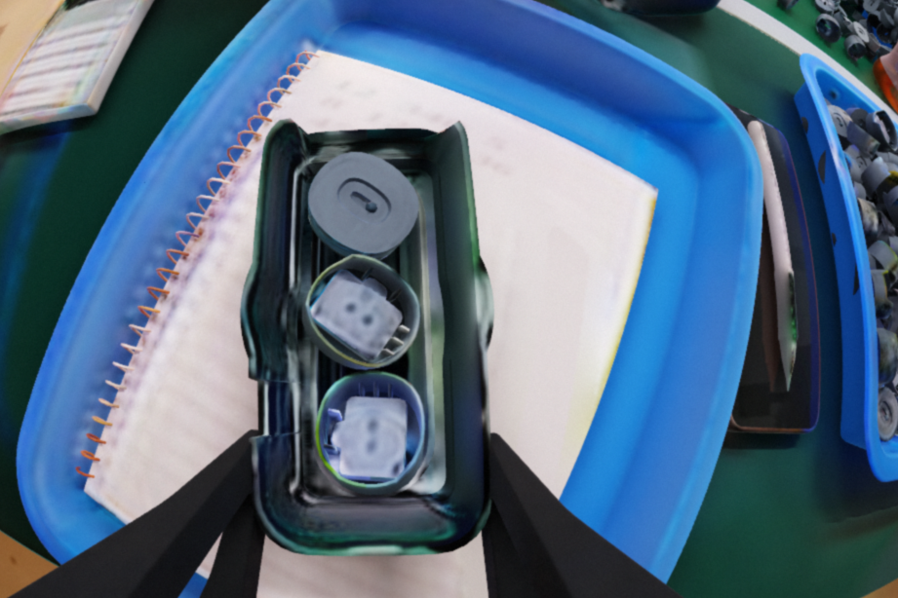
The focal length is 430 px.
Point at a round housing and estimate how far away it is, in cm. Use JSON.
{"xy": [382, 422], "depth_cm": 10.3}
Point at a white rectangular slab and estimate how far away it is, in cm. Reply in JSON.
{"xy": [77, 54], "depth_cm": 15.8}
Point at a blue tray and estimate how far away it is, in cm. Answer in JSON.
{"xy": [819, 128], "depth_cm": 15.0}
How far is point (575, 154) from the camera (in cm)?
14.6
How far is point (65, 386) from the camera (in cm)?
11.8
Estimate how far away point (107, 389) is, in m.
0.135
